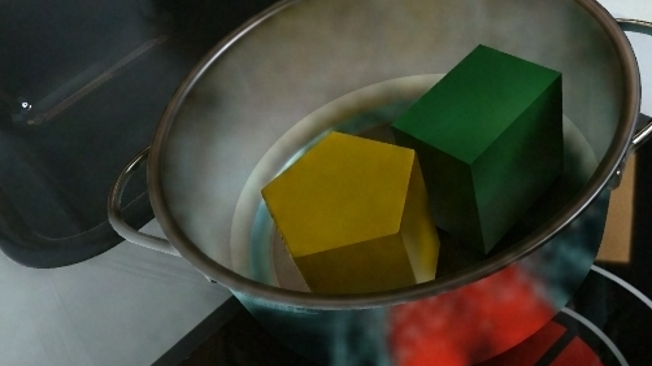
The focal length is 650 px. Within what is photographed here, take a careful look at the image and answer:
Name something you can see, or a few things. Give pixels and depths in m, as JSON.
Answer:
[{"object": "green block", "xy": [473, 191], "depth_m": 0.160}, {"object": "yellow block", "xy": [372, 231], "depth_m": 0.144}]

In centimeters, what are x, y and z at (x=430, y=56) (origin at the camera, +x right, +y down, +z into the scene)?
(3.5, -4.2, 21.7)

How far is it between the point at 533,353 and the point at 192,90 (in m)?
0.116

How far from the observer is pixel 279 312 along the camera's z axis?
0.466 feet

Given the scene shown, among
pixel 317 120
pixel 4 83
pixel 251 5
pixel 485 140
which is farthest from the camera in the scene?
pixel 4 83

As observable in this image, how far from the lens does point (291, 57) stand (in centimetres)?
21.1

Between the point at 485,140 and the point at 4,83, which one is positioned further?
the point at 4,83

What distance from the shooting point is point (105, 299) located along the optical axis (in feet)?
0.709

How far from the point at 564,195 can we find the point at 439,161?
4.8 centimetres

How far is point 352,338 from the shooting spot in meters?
0.140

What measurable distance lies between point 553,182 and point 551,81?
39mm

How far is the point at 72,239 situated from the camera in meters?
0.233

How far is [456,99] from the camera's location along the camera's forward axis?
168 millimetres

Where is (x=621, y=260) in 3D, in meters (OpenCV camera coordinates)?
(0.078, 0.020, 0.169)

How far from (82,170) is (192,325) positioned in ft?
0.649

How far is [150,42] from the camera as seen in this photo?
434 mm

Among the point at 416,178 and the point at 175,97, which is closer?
the point at 416,178

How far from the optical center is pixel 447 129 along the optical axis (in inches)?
6.39
